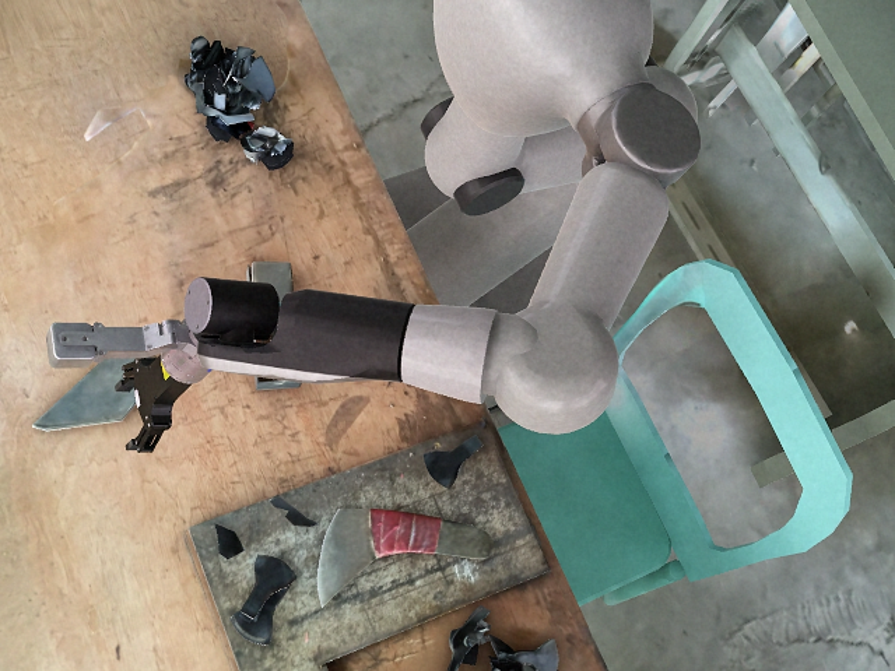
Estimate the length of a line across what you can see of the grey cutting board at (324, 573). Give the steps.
Physical span ≈ 41.9 cm
Opposite edges: (218, 613), (519, 502)
Span in the image = √((519 − 218)² + (613 − 502)²) = 321 px
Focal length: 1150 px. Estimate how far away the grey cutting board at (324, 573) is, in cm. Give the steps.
Depth = focal length × physical span ÷ span in the image = 1150 × 41.9 ÷ 321 = 150.1 cm
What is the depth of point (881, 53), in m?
2.029
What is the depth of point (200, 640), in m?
1.411
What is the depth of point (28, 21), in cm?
165.4
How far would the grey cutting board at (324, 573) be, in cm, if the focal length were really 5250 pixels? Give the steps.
Depth = focal length × physical span ÷ span in the image = 5250 × 41.9 ÷ 321 = 685.3 cm
